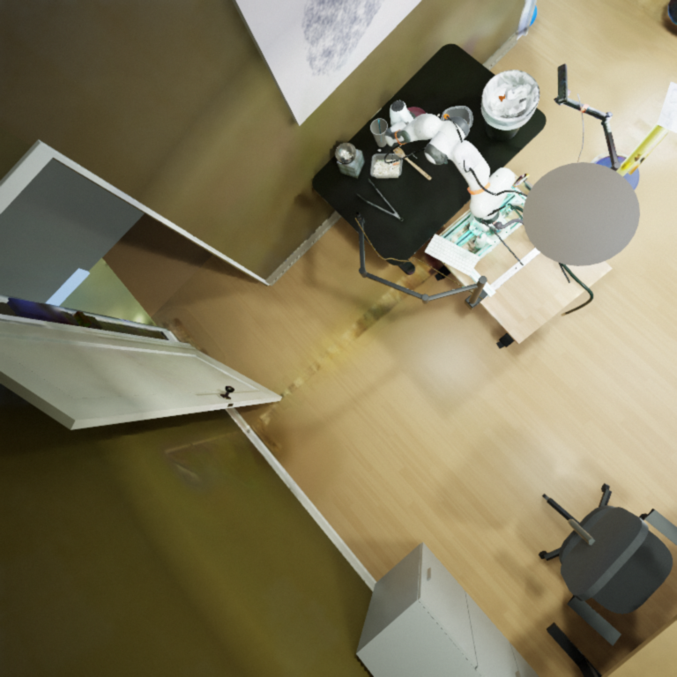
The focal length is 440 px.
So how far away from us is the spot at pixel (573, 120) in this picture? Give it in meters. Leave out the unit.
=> 3.11
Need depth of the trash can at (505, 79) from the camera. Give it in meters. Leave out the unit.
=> 2.28
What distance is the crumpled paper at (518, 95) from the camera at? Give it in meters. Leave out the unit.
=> 2.28
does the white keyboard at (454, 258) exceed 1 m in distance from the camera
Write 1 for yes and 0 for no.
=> 1
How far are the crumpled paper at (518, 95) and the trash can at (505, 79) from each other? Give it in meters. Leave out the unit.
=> 0.11
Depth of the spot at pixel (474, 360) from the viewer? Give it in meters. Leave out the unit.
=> 3.08
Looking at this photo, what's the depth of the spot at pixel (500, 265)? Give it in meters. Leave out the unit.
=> 2.38
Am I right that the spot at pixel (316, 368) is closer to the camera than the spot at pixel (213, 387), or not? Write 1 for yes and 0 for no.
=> 0
